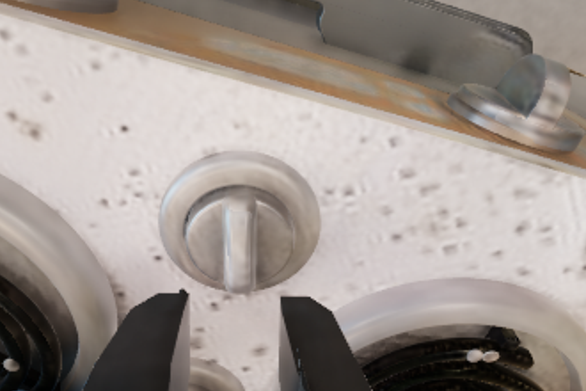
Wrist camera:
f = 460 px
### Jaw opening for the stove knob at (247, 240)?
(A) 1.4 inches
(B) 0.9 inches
A

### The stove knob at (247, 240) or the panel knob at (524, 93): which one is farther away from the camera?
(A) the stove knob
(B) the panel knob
B

